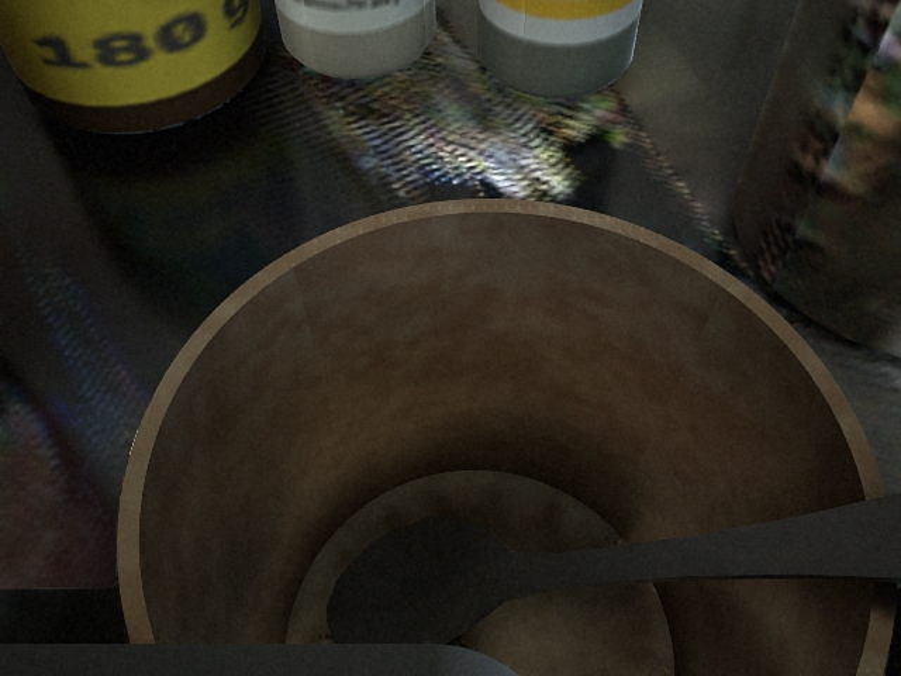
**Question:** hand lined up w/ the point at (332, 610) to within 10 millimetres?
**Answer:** No

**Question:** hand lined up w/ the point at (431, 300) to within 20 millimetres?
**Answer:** No

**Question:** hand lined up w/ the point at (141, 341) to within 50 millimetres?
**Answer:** No

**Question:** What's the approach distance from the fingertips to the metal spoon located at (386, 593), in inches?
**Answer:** 0.8 inches

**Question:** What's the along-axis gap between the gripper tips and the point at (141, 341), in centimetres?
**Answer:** 7.0 centimetres

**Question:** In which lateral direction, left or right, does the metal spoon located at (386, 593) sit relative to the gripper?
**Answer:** Left

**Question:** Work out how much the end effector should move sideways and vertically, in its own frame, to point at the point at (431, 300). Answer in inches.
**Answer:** Left: 0.2 inches, up: 1.8 inches

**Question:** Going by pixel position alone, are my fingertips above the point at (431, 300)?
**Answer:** No

